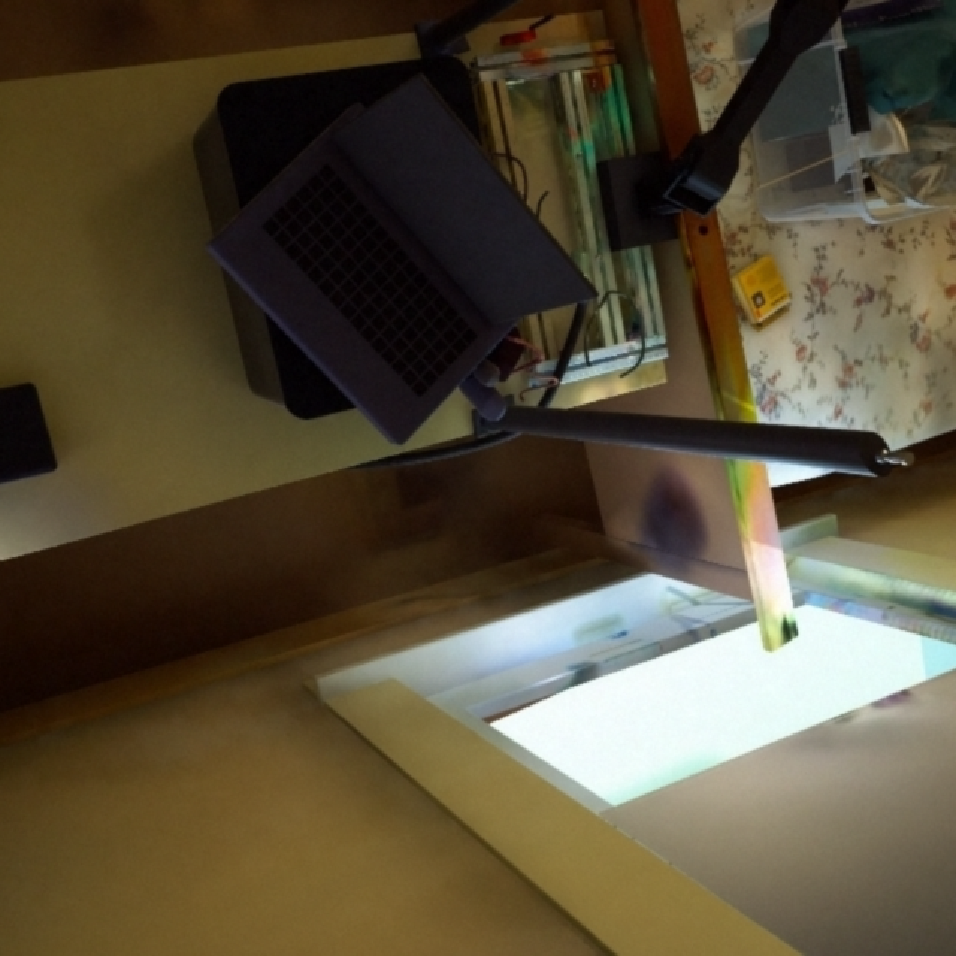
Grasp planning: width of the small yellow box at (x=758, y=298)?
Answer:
I'd put it at 0.3 ft.
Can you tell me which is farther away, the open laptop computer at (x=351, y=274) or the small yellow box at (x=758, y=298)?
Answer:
It would be the small yellow box.
